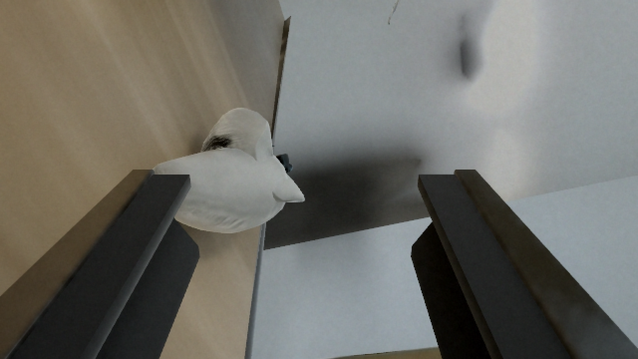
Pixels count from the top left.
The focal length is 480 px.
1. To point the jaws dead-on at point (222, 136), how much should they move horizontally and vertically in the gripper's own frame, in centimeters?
5.0 cm to the left / 3.9 cm down.
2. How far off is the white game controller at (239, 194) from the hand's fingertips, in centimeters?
12.4 cm.
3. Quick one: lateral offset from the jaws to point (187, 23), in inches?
3.3 in to the left.
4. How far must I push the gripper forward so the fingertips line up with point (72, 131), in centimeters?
7.1 cm.
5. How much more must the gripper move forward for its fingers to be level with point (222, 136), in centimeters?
15.8 cm.
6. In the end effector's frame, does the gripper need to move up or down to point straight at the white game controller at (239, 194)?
Down.
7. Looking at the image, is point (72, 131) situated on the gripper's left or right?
Left.
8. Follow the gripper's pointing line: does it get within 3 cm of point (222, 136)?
No.
